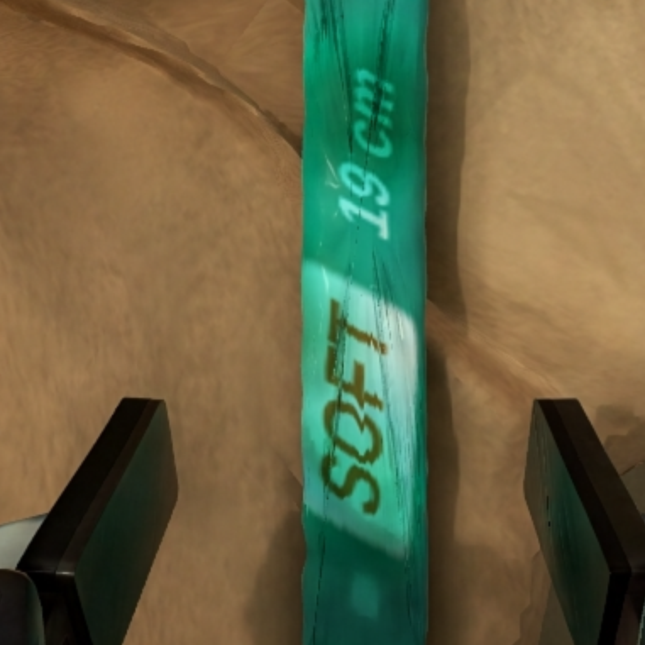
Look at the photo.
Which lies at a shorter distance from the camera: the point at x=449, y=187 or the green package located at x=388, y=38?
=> The green package located at x=388, y=38
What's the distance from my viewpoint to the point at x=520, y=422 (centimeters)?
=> Approx. 15.8 cm
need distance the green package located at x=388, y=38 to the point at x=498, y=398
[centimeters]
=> Approx. 8.9 cm
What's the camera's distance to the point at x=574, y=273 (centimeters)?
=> Approx. 15.8 cm
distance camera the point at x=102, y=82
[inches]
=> Approx. 7.8 in
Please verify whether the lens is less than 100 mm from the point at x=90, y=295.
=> No
